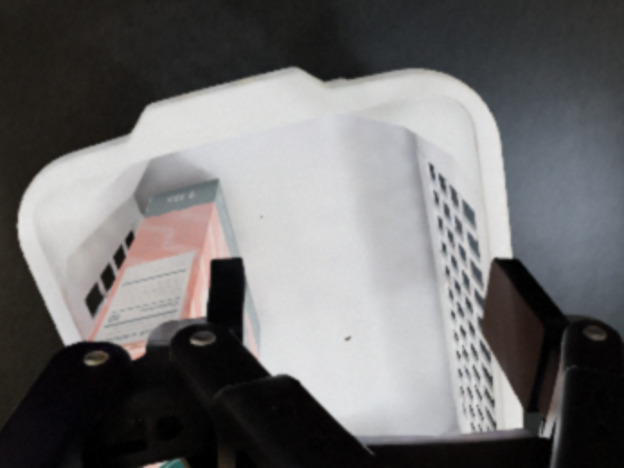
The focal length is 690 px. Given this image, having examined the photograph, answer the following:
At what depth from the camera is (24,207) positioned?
0.844ft

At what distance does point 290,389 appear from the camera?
0.317 feet

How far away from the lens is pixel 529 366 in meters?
0.140

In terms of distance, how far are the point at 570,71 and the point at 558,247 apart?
0.348ft

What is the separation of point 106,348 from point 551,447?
0.075 metres

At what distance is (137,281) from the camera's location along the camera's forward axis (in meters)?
0.272

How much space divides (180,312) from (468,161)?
0.399 ft

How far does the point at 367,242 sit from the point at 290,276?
1.93 inches

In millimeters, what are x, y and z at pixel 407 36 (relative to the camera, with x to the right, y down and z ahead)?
(50, -103, 349)

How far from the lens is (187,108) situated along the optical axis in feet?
0.806

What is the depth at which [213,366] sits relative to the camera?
0.356 ft

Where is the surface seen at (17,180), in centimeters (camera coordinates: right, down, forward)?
(-16.9, -3.3, 37.1)

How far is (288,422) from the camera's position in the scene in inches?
3.52

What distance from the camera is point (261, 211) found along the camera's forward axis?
381 millimetres

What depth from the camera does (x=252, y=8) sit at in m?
0.341

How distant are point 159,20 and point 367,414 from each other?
0.274 meters

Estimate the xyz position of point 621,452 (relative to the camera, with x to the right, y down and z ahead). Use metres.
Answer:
(0.043, 0.029, 0.085)

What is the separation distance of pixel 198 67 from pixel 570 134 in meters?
0.208
